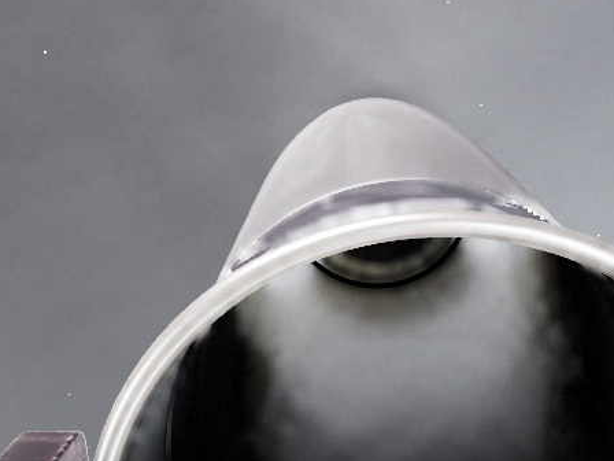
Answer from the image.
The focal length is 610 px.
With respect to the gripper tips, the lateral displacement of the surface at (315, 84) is 28 millimetres left.
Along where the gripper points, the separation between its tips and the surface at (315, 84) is 213 millimetres.
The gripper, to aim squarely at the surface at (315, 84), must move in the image up.
